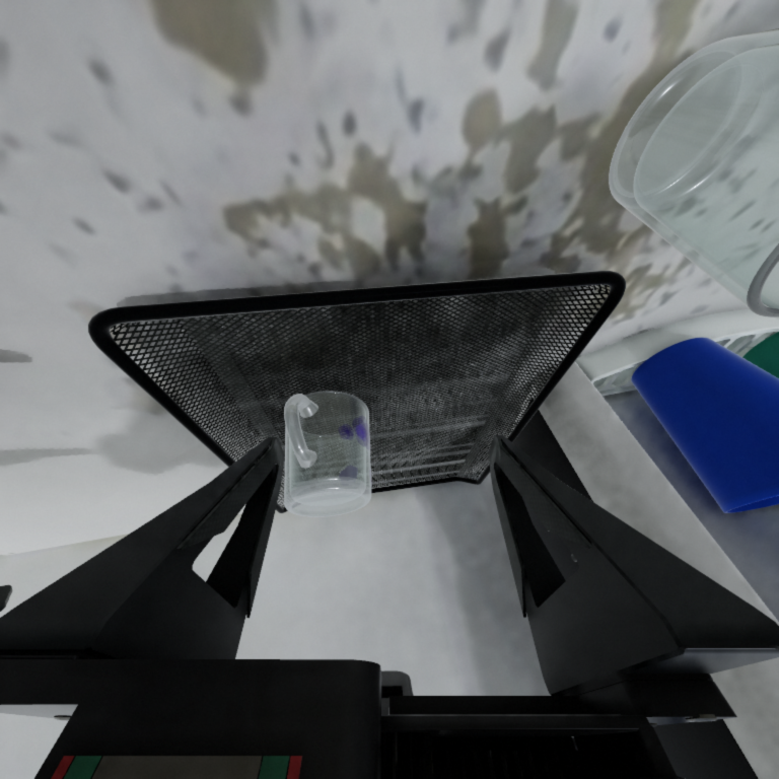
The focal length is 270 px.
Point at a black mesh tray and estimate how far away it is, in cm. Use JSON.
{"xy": [236, 383], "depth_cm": 20.2}
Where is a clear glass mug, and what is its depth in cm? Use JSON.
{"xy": [320, 456], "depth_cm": 18.8}
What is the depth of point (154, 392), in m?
0.155
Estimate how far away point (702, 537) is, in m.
0.156
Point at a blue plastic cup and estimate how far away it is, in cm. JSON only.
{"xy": [681, 377], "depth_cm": 19.4}
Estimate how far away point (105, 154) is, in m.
0.105
